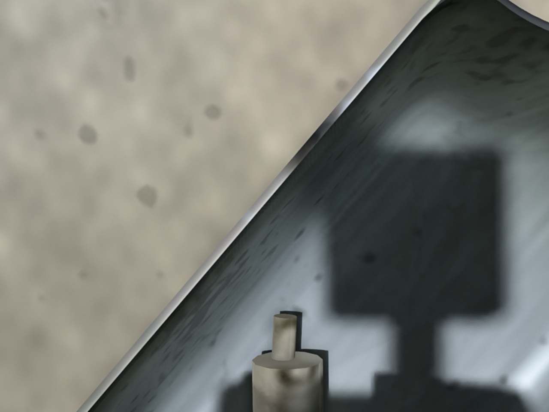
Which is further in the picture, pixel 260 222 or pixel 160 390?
pixel 160 390

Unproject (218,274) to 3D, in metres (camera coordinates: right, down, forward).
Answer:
(-0.011, 0.014, 0.125)

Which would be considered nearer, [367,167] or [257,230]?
[257,230]

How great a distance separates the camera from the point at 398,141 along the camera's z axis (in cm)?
16.1

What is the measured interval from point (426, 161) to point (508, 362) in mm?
56

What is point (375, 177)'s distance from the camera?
0.533 feet

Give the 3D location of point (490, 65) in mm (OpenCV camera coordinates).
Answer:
(45, -29, 133)

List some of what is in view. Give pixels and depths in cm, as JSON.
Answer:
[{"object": "small cylinder", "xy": [281, 374], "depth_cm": 14.6}]

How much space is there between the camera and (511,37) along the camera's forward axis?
0.122m

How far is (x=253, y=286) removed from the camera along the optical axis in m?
0.158

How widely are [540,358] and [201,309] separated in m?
0.091

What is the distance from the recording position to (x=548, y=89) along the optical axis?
0.134m

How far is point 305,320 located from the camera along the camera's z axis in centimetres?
16.5

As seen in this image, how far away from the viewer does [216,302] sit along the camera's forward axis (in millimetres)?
139

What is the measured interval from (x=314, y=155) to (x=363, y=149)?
30mm

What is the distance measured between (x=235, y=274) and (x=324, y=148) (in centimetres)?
3.3

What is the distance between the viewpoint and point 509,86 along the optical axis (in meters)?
0.137
